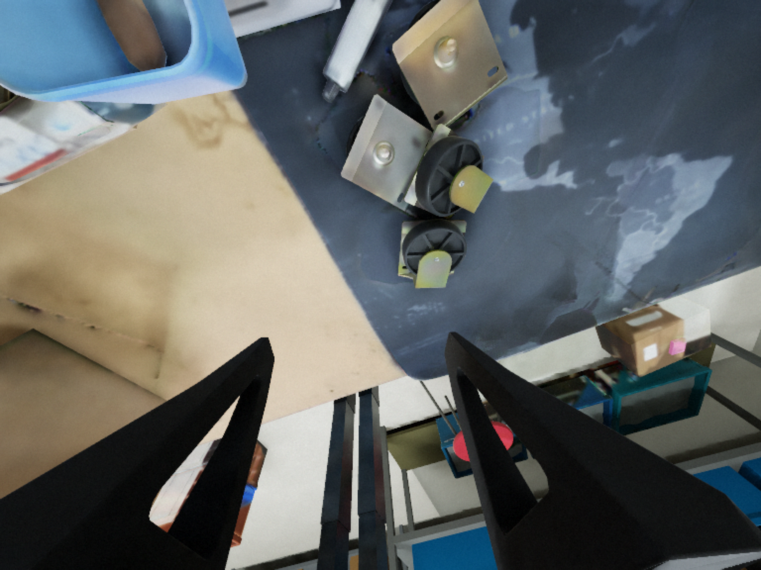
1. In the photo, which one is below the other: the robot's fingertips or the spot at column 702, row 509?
The spot at column 702, row 509
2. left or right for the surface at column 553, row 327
Right
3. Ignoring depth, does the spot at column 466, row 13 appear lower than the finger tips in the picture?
No
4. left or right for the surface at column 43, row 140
Left
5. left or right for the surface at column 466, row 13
Right
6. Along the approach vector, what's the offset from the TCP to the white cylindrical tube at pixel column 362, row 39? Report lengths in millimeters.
120 mm
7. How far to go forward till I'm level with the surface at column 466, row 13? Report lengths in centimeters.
11.6 cm
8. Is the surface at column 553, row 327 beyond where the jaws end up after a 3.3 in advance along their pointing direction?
Yes
